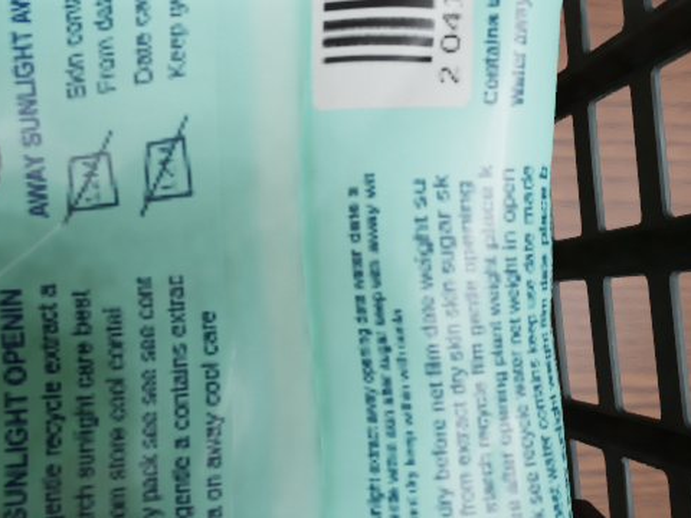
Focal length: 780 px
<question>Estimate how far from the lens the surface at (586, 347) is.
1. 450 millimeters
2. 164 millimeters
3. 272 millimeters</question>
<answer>3</answer>
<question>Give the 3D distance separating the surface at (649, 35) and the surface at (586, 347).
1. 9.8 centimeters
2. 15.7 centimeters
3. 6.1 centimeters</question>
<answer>2</answer>
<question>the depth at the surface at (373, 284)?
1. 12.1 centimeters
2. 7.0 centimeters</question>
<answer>2</answer>
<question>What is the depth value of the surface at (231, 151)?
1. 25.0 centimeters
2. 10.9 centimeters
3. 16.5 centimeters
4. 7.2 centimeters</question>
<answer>4</answer>
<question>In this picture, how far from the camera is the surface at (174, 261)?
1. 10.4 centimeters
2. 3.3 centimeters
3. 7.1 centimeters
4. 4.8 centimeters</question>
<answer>3</answer>
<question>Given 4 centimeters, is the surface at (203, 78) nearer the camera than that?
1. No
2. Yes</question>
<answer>1</answer>
